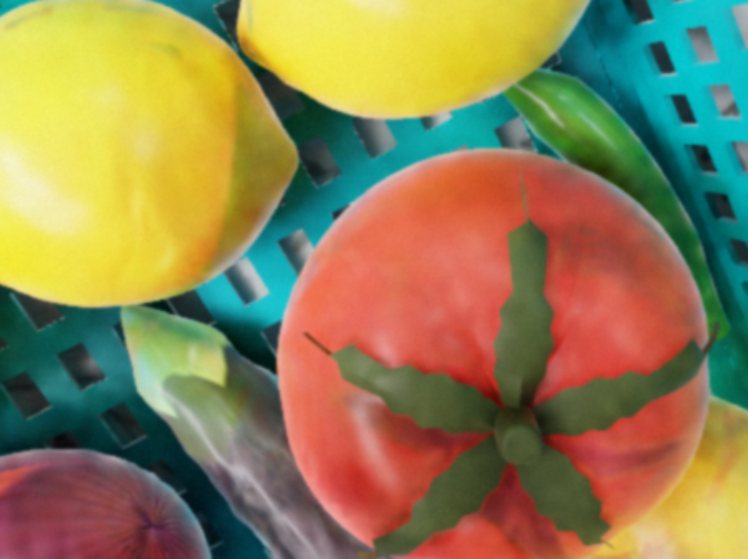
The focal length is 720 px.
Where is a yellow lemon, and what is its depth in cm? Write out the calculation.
Location: (49, 128)
Opposite edges: (11, 10), (180, 294)
Span in pixels = √((180 - 11)² + (294 - 10)²) = 330 px
True span ≈ 5.2 cm
Depth = focal length × true span / span in pixels = 720 × 5.2 / 330 = 11.3 cm
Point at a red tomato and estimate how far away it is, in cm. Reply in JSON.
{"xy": [472, 325], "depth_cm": 10.1}
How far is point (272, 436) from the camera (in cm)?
14.8
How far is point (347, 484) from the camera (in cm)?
10.5
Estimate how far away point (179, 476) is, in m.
0.170
